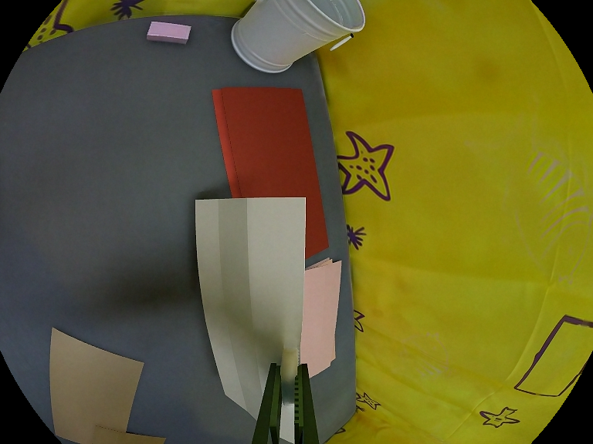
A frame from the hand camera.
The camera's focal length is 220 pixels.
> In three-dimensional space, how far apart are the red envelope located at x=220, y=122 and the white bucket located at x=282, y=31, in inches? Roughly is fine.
It's about 4 inches.
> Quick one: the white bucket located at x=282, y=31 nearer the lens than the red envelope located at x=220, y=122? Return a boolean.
True
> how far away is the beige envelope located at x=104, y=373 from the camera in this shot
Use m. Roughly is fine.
It's roughly 0.13 metres from the lens.
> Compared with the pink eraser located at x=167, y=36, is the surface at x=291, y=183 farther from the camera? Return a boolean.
True
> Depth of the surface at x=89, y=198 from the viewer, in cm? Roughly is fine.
Approximately 13 centimetres.
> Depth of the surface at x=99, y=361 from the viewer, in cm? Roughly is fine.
About 13 centimetres from the camera.
